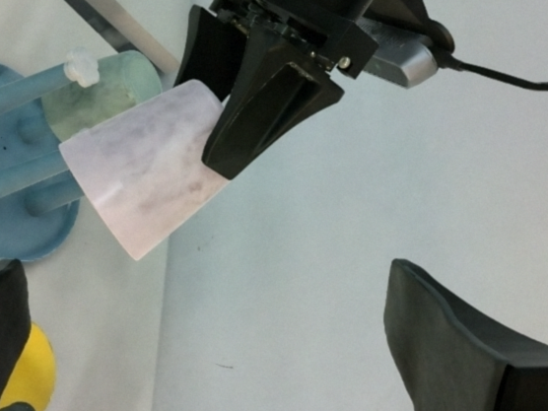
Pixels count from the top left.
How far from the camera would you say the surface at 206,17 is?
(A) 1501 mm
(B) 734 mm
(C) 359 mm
(C) 359 mm

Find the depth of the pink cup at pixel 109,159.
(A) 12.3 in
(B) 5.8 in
(A) 12.3 in

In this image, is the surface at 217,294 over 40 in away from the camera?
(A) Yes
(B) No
(B) No

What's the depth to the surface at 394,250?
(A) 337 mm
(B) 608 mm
(B) 608 mm

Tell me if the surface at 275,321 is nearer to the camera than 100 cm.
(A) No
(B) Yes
(B) Yes

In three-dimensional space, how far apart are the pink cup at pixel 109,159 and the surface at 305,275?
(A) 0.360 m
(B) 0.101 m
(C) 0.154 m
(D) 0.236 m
(A) 0.360 m

